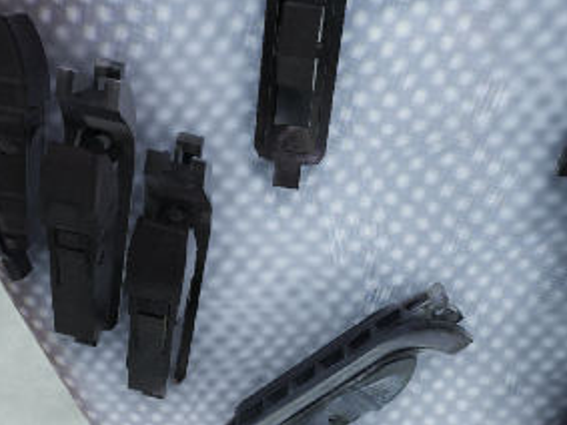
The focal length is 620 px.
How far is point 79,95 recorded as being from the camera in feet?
0.454

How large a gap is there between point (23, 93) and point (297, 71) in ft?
0.198

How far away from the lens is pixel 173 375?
0.562 ft

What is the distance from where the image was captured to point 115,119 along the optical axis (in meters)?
0.142

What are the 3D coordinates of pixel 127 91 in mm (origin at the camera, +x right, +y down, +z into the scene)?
(-34, -26, 141)

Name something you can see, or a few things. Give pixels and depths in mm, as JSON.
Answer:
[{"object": "dark plastic strip", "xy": [411, 319], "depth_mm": 152}, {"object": "dark grey plastic component", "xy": [385, 379], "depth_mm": 156}]

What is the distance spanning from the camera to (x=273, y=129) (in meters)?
0.147

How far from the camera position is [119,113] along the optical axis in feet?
0.455

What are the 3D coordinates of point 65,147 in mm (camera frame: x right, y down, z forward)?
(-47, -14, 137)

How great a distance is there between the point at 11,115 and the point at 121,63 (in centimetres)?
2.7

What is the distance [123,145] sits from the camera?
5.99 inches

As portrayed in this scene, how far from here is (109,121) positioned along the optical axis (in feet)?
0.473

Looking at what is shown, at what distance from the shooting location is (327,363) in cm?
16.5
